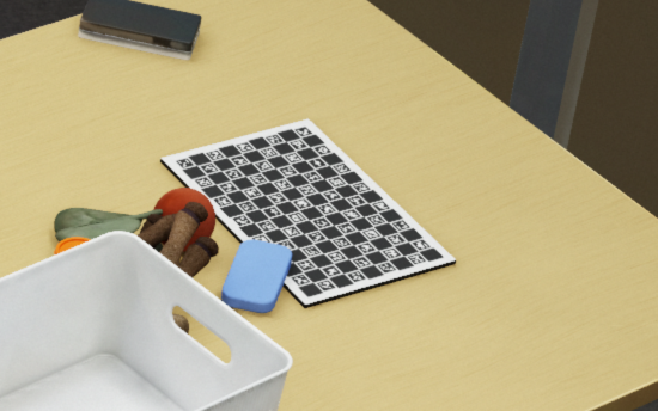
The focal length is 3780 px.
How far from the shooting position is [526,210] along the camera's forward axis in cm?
450.2

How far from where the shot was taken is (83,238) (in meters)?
4.231

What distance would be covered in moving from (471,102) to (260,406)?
2.832ft

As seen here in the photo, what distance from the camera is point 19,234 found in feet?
14.169

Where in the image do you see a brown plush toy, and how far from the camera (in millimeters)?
(158,232), 4245 millimeters

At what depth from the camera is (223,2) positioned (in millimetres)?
4782

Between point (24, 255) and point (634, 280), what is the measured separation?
0.715 meters

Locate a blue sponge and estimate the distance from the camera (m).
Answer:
(250,271), 4.291 m

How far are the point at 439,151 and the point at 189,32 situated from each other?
1.150 ft

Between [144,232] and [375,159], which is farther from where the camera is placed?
[375,159]

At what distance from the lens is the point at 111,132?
451.3 centimetres

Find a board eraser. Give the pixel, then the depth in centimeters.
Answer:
(172, 26), 467.0 centimeters

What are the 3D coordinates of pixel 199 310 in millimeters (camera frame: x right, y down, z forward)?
(-138, 111, 4020)

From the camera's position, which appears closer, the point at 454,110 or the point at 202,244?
the point at 202,244

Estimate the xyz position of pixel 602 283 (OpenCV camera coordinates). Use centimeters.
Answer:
(31.9, 9.1, 440.3)

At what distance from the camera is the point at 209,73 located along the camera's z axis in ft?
15.244

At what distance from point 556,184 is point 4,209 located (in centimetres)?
68.1

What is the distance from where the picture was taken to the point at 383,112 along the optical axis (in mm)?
4630

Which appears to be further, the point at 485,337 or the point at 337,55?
the point at 337,55

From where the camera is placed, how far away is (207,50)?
468.7 centimetres
